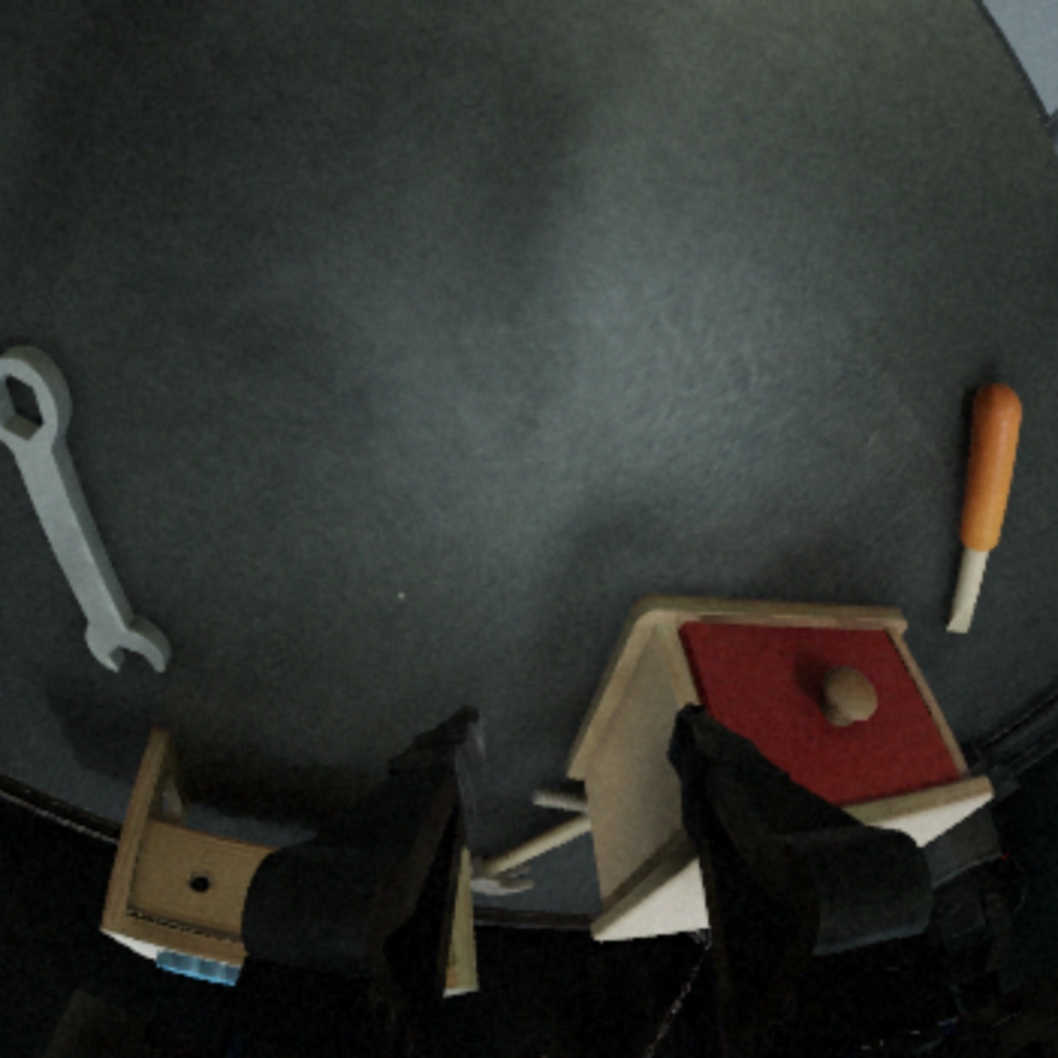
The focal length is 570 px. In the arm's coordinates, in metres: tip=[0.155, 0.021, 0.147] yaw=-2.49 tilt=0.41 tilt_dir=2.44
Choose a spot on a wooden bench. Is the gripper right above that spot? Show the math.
Wooden bench: at (188, 926)
Spot straight below the gripper: (550, 515)
Error right in the picture ≈ -0.196 m
Error up in the picture ≈ -0.152 m
Picture right, in the arm's axes = (cos(yaw), sin(yaw)) = (cos(-2.49), sin(-2.49)) = (-0.795, -0.606)
Picture up, in the arm's axes = (-sin(yaw), cos(yaw)) = (0.606, -0.795)
Move = error right · picture right + error up · picture up = -0.196 · (-0.795, -0.606) + (-0.152) · (0.606, -0.795) = (0.064, 0.240) m
Target = tip + move = (0.155, 0.021) + (0.064, 0.240) = (0.219, 0.261) m
Length of the move = √(0.064² + 0.240²) = 0.248 m
Lined up (within 0.02 m)? 0.248 ≥ 0.02, so no
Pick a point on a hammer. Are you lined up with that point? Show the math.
Hammer: at (501, 866)
Spot straight below the gripper: (550, 515)
Error right in the picture ≈ -0.042 m
Error up in the picture ≈ -0.331 m
Picture right, in the arm's axes = (cos(yaw), sin(yaw)) = (cos(-2.49), sin(-2.49)) = (-0.795, -0.606)
Picture up, in the arm's axes = (-sin(yaw), cos(yaw)) = (0.606, -0.795)
Move = error right · picture right + error up · picture up = -0.042 · (-0.795, -0.606) + (-0.331) · (0.606, -0.795) = (-0.167, 0.289) m
Target = tip + move = (0.155, 0.021) + (-0.167, 0.289) = (-0.012, 0.310) m
Length of the move = √((-0.167)² + 0.289²) = 0.334 m
Lined up (within 0.02 m)? 0.334 ≥ 0.02, so no
